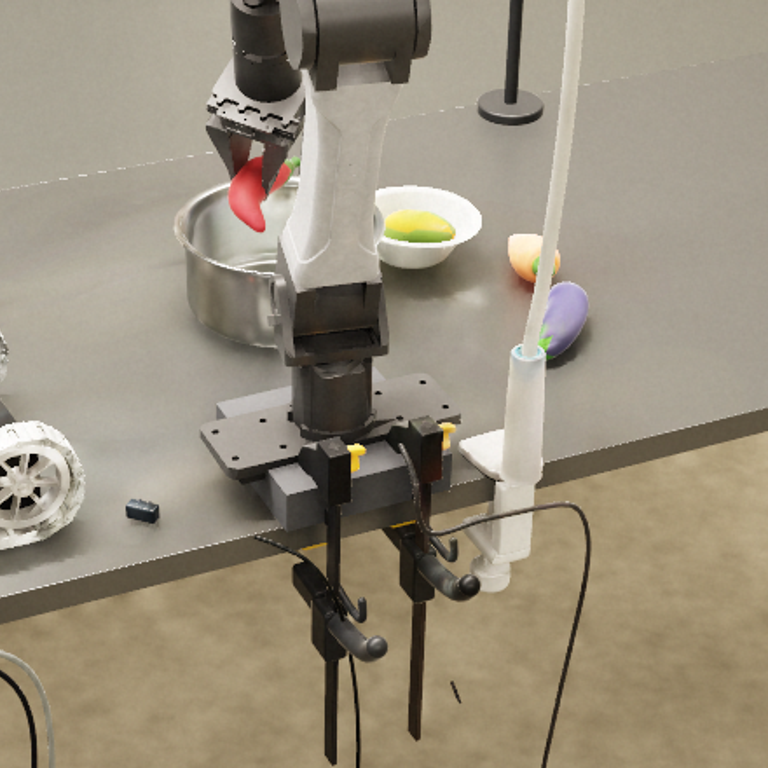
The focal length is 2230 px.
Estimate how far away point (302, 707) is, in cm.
266.4
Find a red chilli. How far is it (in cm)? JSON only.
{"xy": [248, 189], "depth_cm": 188.8}
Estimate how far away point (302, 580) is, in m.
1.76
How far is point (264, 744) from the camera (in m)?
2.61
